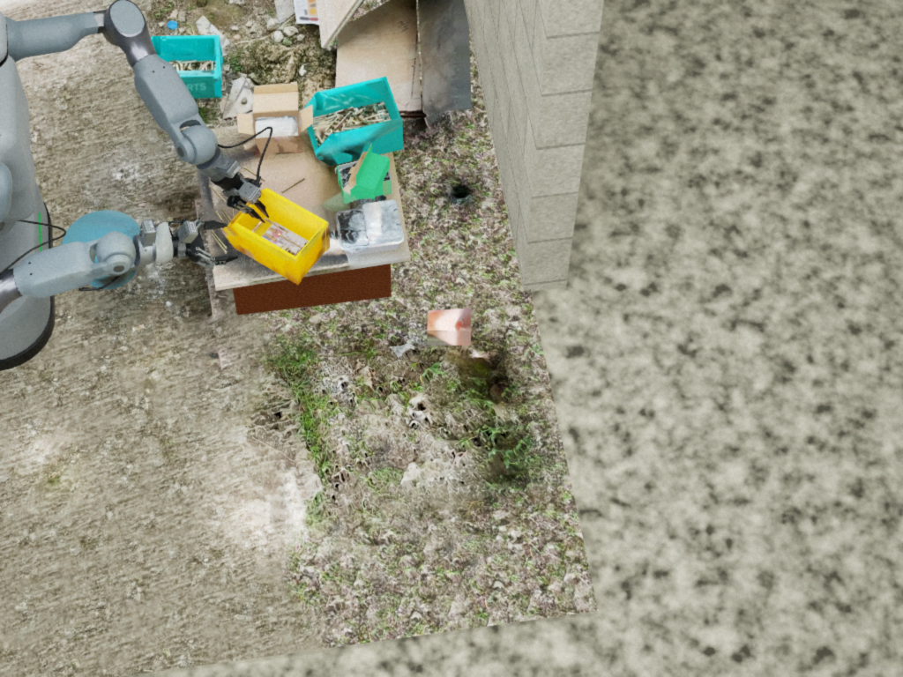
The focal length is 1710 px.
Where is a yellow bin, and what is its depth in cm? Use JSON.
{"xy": [294, 219], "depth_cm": 445.2}
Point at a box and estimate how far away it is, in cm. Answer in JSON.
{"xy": [364, 183], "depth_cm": 445.5}
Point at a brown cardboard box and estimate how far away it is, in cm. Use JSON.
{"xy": [263, 107], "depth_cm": 462.5}
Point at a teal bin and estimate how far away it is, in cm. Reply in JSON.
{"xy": [375, 88], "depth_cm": 463.2}
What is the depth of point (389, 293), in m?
4.651
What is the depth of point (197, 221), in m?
4.251
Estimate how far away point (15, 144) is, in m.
3.949
